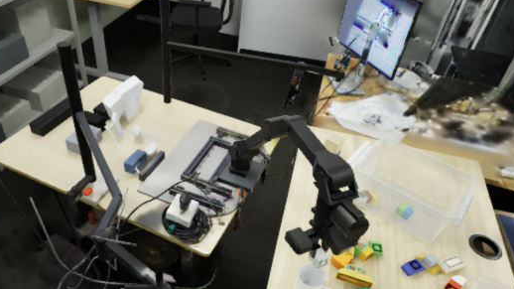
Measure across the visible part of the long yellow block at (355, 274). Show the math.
True span ≈ 9.1 cm
Endpoints: (339, 269), (372, 280)
Apparent span = √((372 - 339)² + (280 - 269)²) = 35 px
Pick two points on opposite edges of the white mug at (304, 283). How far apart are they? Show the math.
True span ≈ 8.4 cm
Endpoints: (293, 286), (325, 279)
Apparent span = √((325 - 293)² + (286 - 279)²) = 33 px
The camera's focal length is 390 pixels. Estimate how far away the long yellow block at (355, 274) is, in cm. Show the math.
Distance from the camera = focal length · true span / apparent span = 390 · 9.1 / 35 = 101.4 cm
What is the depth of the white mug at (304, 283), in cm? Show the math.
Distance from the camera = focal length · true span / apparent span = 390 · 8.4 / 33 = 99.3 cm
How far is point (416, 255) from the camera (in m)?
1.184
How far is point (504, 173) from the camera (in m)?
1.626
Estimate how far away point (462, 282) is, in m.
1.086
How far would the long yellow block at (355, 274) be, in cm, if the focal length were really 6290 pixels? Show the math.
Distance from the camera = focal length · true span / apparent span = 6290 · 9.1 / 35 = 1635.4 cm
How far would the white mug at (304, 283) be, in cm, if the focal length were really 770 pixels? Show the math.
Distance from the camera = focal length · true span / apparent span = 770 · 8.4 / 33 = 196.0 cm
